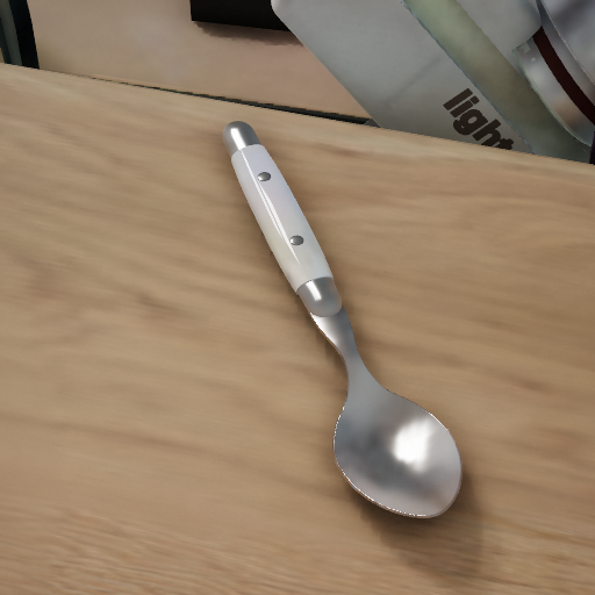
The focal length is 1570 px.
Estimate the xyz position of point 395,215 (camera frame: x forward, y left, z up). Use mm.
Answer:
(527, -33, 27)

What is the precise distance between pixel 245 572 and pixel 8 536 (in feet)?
0.23

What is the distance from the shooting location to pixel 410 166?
53.9 centimetres

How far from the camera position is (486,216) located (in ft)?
1.73

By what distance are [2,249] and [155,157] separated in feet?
0.20

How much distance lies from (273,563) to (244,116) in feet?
0.57

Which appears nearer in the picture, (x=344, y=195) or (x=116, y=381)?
(x=116, y=381)

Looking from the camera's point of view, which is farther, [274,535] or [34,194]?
[34,194]

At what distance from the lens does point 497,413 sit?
48.2 cm

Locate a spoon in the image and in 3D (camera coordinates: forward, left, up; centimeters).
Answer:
(378, 424), at (47.7, -2.5, -3.9)

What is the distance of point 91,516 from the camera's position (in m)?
0.46

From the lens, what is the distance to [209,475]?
18.46 inches

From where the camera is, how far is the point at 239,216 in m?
0.53

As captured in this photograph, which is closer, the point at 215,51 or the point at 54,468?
the point at 54,468

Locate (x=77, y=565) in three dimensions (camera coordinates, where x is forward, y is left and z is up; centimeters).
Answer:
(45.2, 6.3, -7.7)

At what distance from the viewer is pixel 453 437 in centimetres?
47.7

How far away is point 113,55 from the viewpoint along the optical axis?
2.526ft

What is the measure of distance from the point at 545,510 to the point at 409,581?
0.05 meters
